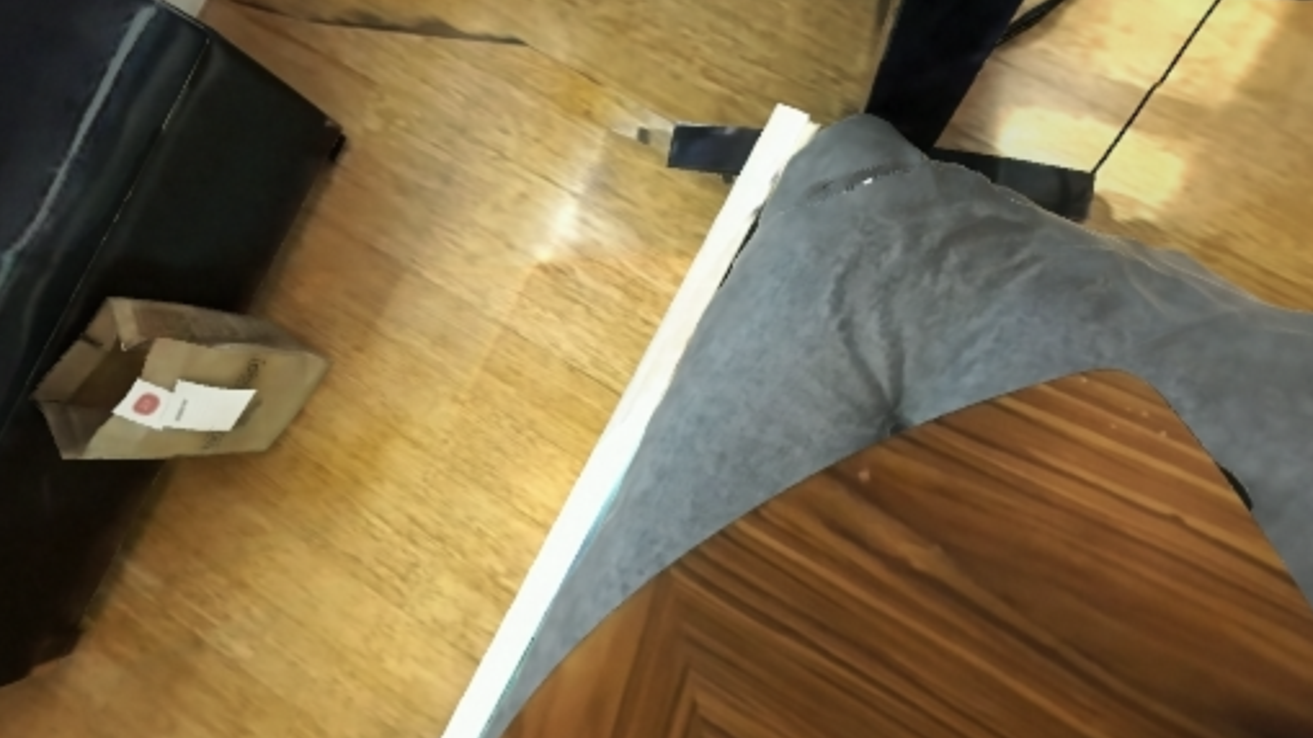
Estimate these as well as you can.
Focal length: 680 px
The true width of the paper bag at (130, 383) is ten inches.
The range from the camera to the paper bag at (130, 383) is forty-four inches.
